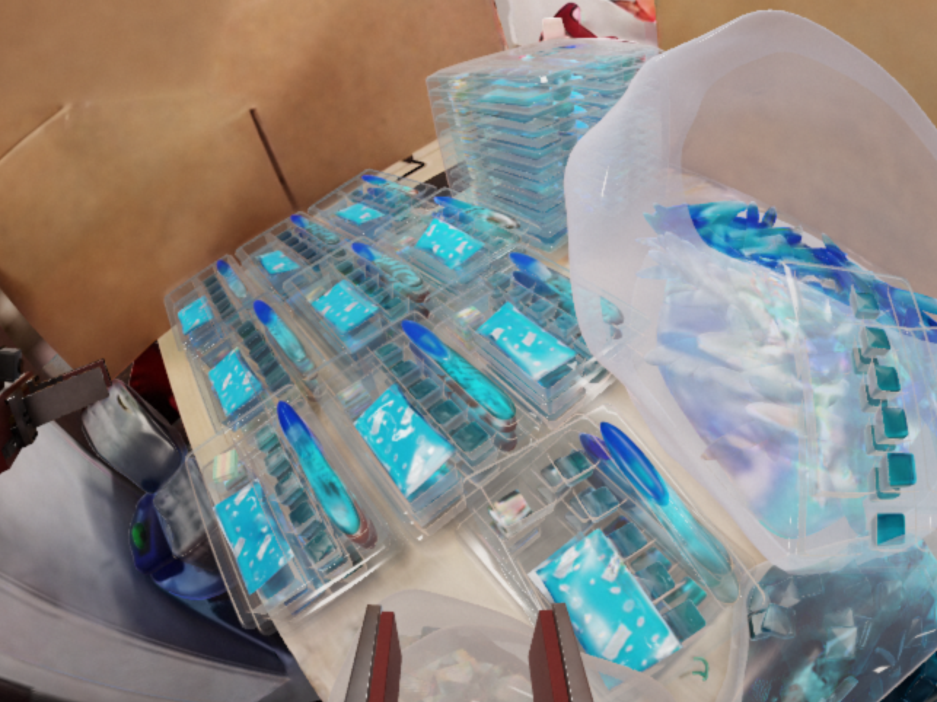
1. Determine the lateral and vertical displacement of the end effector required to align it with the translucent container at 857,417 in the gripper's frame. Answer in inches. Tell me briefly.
Approximately 8.6 in to the right and 0.3 in up.
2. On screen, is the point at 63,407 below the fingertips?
No.
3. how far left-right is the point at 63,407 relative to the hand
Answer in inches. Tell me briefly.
Estimate: 11.7 in to the left.
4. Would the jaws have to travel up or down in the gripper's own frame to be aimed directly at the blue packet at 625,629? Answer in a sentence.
To aim directly at the blue packet at 625,629, the end effector must shift, in its own frame, down.
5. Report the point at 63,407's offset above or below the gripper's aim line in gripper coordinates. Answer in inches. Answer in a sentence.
The up/down offset of the point at 63,407 from the tool axis, in gripper coordinates, is 0.9 in down.
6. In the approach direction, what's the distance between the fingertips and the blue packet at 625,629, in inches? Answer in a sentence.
That'd be 1.9 in.
